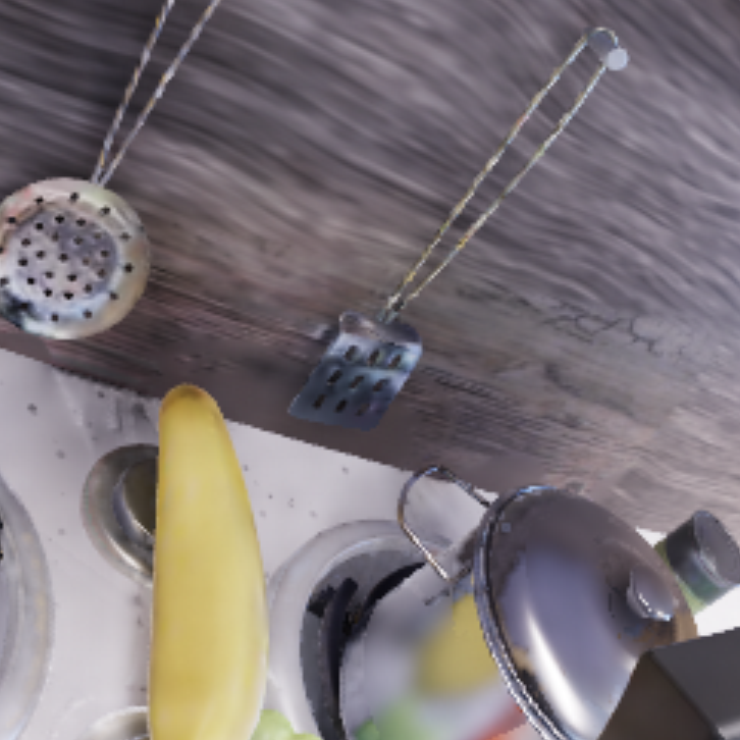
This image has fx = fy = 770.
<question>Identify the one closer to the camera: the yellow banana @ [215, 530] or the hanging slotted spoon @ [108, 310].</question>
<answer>Should be the yellow banana.</answer>
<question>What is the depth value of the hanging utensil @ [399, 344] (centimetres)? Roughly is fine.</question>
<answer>Estimated at 26 cm.</answer>
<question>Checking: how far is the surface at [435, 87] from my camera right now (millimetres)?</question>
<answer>The surface at [435, 87] sits about 207 mm away.</answer>
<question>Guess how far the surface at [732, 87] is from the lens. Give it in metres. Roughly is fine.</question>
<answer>Estimated at 0.22 m.</answer>
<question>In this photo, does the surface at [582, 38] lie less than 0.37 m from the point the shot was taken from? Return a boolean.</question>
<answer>true</answer>
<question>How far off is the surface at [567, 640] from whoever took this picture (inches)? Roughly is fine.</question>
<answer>The surface at [567, 640] sits about 7 in away.</answer>
